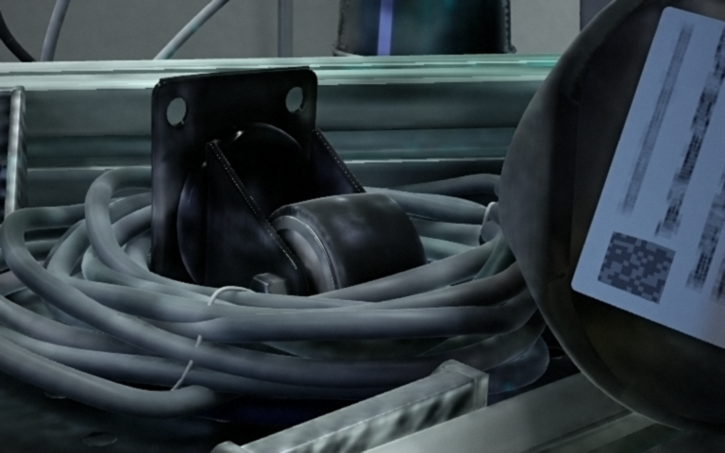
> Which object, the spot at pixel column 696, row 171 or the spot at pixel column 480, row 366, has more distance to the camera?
I'd go with the spot at pixel column 480, row 366.
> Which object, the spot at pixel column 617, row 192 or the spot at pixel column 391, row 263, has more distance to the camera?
I'd go with the spot at pixel column 391, row 263.
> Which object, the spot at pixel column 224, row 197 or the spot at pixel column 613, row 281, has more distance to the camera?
I'd go with the spot at pixel column 224, row 197.
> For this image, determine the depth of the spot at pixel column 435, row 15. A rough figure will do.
Approximately 52 centimetres.
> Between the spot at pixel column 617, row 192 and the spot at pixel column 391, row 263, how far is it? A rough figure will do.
My estimate is 13 centimetres.
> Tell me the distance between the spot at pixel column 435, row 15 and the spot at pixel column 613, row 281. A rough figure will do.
My estimate is 38 centimetres.
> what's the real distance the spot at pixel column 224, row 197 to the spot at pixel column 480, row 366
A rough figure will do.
They're about 7 centimetres apart.
